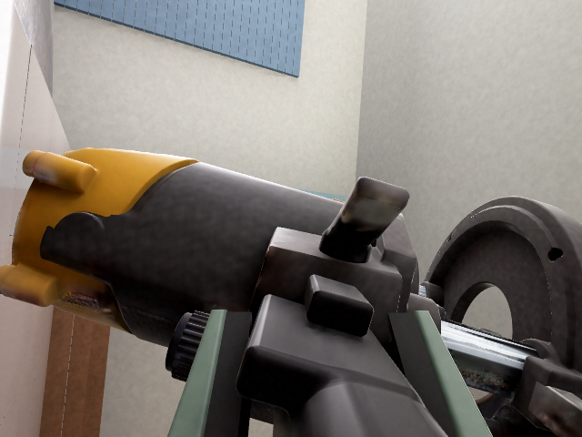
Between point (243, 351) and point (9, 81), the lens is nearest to point (243, 351).
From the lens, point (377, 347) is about 10 cm away.
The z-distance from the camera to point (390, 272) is 13 cm.
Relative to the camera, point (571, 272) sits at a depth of 14 cm.
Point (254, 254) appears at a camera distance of 15 cm.
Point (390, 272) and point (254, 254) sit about 6 cm from each other.
